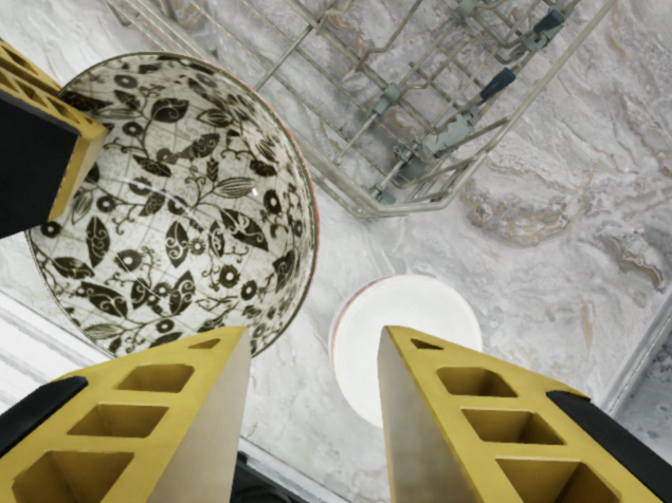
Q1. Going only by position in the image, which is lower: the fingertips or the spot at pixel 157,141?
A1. the fingertips

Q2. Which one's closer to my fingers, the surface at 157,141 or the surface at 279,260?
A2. surface at 279,260

